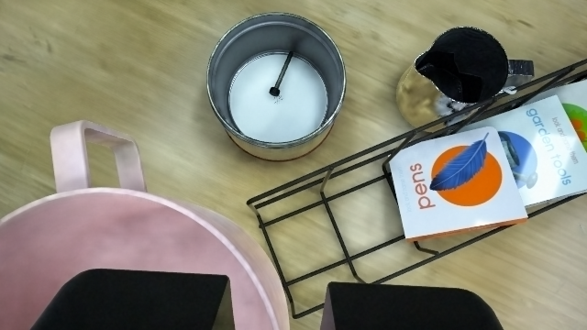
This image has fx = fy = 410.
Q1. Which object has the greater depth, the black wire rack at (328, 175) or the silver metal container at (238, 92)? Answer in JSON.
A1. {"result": "silver metal container"}

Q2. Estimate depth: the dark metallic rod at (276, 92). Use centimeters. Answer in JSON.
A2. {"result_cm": 38.3}

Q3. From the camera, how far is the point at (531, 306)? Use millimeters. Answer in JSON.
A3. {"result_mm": 390}

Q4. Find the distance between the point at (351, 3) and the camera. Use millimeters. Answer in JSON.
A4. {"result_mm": 435}

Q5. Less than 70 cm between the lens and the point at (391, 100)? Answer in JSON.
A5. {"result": true}

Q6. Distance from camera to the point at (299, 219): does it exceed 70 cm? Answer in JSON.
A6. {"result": false}

